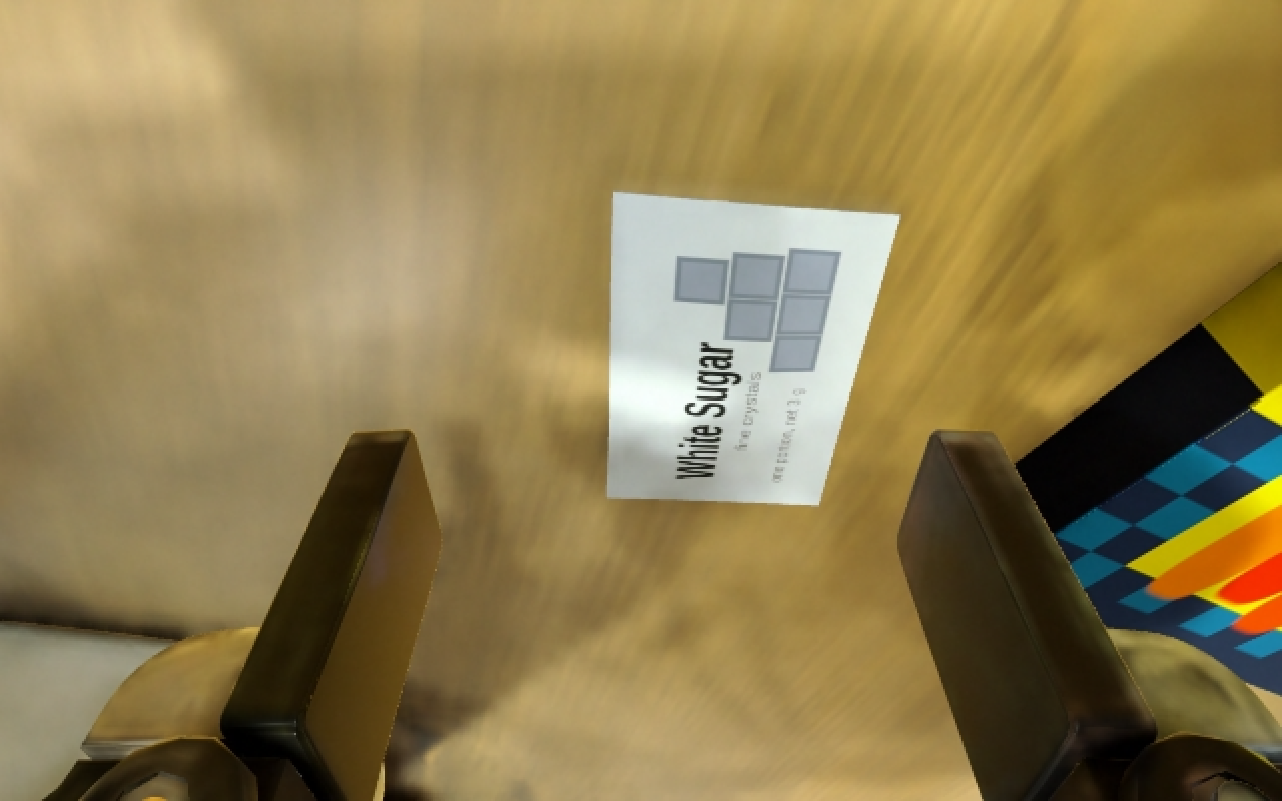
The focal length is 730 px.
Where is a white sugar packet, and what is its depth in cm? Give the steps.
Position in the image: (710, 289)
Edges: (611, 344), (859, 359)
Apparent size = √((859 − 611)² + (359 − 344)²) = 248 px
Real size ≈ 3.6 cm
Distance = focal length × real size / apparent size = 730 × 3.6 / 248 = 10.6 cm
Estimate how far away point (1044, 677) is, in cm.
6.2
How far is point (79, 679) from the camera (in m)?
0.150
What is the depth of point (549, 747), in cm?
20.9
